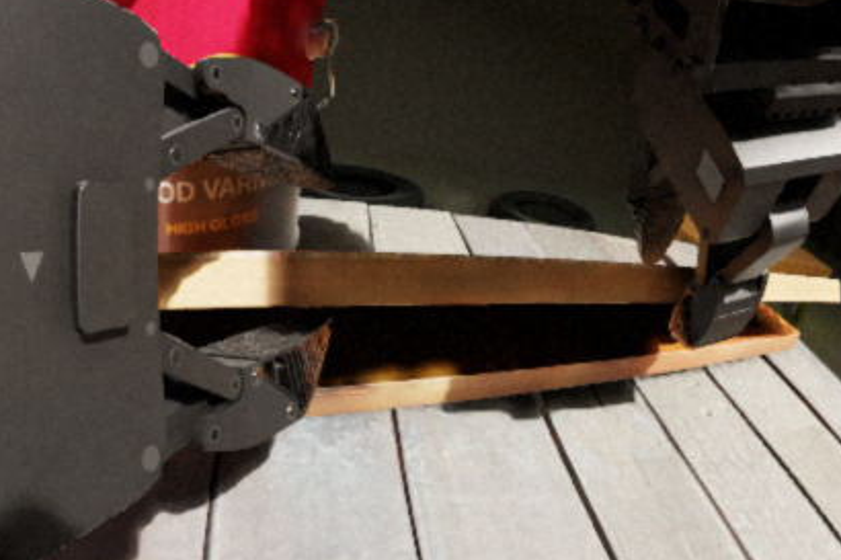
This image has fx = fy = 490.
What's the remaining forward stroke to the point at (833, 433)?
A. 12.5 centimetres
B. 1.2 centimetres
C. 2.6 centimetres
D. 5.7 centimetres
A.
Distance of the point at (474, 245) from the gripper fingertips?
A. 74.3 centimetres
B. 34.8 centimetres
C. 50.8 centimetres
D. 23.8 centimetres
D.
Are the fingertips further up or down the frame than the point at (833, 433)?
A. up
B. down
A.
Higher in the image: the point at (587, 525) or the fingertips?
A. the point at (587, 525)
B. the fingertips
B.
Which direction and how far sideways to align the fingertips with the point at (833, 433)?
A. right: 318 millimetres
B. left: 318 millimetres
A.
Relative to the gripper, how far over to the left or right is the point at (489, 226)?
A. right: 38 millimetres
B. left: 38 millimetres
A.
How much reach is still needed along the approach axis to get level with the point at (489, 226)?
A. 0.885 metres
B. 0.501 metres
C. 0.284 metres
C.
